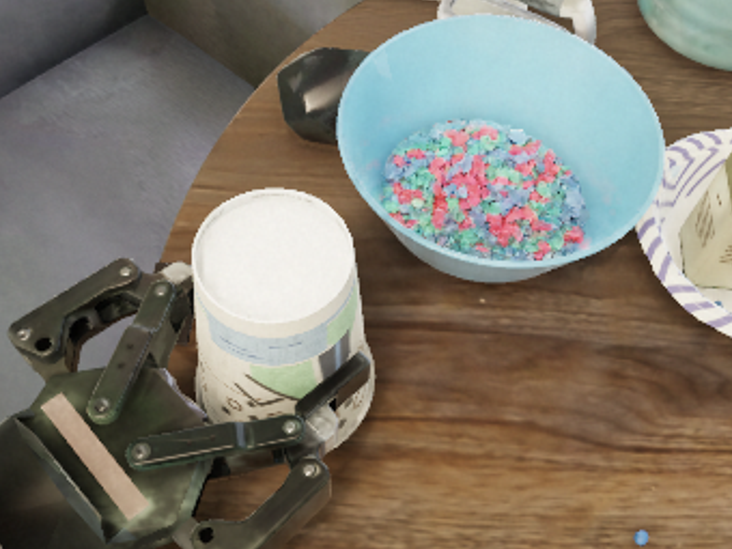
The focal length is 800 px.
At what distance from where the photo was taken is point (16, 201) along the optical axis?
1274 mm

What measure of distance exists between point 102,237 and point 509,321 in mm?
940

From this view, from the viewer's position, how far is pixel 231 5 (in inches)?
51.68

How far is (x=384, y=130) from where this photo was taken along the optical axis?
0.477 meters

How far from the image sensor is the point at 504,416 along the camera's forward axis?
41.5 cm

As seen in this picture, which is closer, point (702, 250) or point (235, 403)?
point (235, 403)

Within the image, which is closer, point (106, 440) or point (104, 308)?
point (106, 440)

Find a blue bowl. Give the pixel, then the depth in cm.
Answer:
(603,149), 46.9 cm

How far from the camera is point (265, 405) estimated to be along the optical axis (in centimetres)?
33.5

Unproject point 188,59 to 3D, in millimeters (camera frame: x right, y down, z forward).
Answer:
(-312, -379, 1448)

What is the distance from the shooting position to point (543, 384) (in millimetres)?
425

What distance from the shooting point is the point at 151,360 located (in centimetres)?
34.3

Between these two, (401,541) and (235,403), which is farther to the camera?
(401,541)

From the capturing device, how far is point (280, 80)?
48.3cm

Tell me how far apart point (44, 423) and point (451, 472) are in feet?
0.629

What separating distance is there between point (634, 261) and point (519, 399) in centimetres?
11.7

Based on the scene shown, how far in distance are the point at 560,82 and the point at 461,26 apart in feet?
0.224

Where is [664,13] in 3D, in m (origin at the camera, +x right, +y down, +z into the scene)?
(0.205, -0.178, 0.549)
